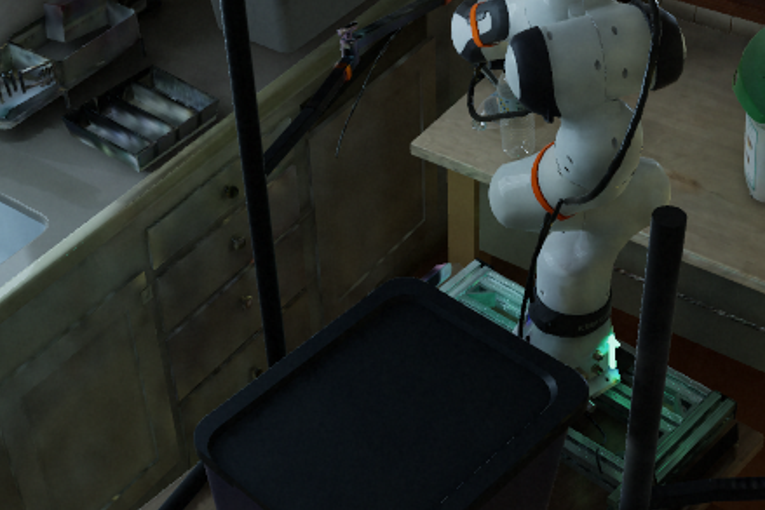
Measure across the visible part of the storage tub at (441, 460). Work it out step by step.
Physical span ≈ 49.9 cm
Opposite edges: (206, 417), (579, 417)
Span in the image = 579 - 206 = 373 px
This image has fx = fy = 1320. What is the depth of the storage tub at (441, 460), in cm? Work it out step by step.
Depth = focal length * physical span / span in the image = 1320 * 49.9 / 373 = 176.6 cm
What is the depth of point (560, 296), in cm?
198.6
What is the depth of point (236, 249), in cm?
278.9
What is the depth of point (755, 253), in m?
2.153
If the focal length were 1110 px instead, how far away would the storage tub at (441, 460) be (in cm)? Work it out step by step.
Depth = focal length * physical span / span in the image = 1110 * 49.9 / 373 = 148.5 cm
